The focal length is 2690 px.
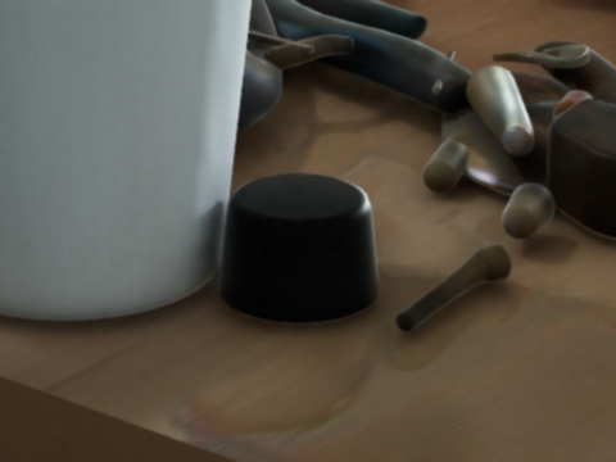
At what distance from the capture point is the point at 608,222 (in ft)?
1.680

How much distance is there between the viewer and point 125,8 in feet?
1.476

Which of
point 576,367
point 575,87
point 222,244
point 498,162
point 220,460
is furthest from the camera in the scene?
point 575,87

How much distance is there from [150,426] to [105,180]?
4.8 cm

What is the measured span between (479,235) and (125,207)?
3.22 inches

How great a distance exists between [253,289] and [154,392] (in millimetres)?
34

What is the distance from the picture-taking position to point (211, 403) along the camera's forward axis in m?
0.450

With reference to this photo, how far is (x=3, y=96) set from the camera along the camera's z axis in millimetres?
457

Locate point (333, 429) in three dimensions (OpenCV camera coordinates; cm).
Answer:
(0.4, 3.3, 44.1)

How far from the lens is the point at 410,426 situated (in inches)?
17.42

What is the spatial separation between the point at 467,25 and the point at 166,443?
0.734ft

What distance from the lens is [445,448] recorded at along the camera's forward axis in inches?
17.14

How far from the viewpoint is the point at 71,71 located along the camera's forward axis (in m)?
0.453

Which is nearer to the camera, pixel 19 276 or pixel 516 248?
pixel 19 276

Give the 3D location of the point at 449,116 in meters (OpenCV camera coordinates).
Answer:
(0.030, -0.024, 0.565)

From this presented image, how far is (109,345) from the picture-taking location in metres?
0.470

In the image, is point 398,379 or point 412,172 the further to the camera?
point 412,172
